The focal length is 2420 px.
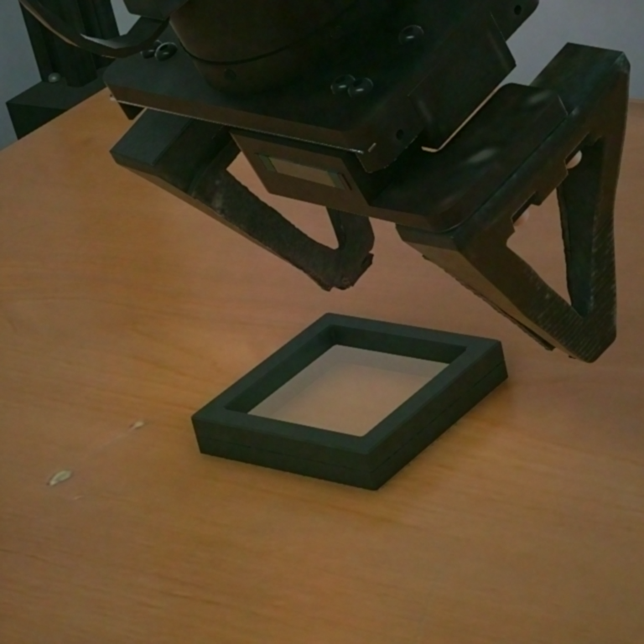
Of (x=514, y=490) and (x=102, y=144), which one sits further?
(x=102, y=144)

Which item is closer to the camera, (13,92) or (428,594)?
(428,594)

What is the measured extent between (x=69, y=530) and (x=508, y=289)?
0.204 meters

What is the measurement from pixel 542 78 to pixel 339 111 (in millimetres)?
55

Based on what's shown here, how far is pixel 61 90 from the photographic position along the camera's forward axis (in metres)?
1.119

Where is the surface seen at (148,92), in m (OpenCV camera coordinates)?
(-0.043, -0.057, 0.599)

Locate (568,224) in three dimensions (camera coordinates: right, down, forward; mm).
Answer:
(61, -24, 598)

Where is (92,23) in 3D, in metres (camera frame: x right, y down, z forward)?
(-0.107, -0.139, 1.126)

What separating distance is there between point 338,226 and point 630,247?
16.9 centimetres

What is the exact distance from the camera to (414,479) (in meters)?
0.704

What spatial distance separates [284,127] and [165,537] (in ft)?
0.596

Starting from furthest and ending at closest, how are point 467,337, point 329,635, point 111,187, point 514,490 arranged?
point 111,187
point 467,337
point 514,490
point 329,635

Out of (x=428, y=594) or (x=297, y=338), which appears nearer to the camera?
(x=428, y=594)

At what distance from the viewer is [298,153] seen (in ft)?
1.851

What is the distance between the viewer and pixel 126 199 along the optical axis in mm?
942

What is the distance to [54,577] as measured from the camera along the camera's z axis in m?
0.698

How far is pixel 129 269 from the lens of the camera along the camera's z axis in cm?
88.2

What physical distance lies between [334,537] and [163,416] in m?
0.108

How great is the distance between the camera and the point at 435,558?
0.664 metres

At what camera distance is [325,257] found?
0.668 m

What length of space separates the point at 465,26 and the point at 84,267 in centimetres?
36.0

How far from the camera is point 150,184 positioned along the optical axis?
95.1cm

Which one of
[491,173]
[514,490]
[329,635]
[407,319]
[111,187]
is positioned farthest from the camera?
[111,187]
